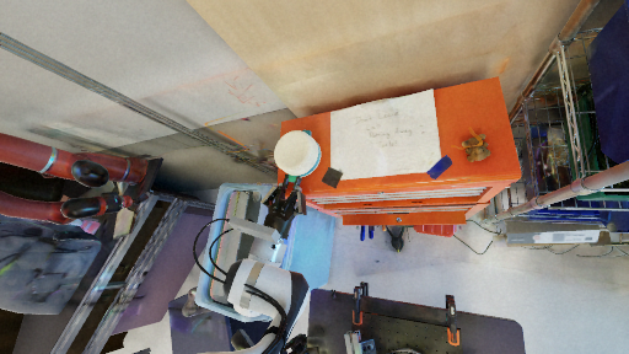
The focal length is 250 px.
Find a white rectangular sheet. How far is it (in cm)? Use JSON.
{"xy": [385, 122], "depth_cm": 66.6}
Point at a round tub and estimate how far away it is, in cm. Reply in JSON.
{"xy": [307, 153], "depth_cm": 64.5}
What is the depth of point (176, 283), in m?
1.98
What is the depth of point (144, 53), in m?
0.64
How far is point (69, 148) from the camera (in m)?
1.30
